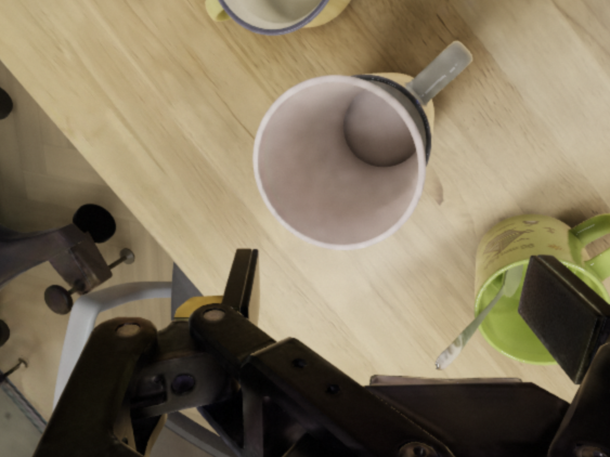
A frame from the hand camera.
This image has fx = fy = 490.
Input: What distance is the cup at (431, 86) from the camera at, in cm? No need to be exact. Say it as you would aloud.
Output: Thirty-one centimetres
Input: depth from camera for the spoon at (454, 348)
In cm, please. No need to be exact. Say it as you would aloud.
Output: Thirty-two centimetres
Input: How far away from the viewer does pixel (558, 24) sit, in cm? No need to be exact. Say it as you would aloud.
Output: Thirty-seven centimetres
Input: Distance from camera: which is greater, pixel (261, 270) or pixel (468, 76)?
Output: Pixel (261, 270)
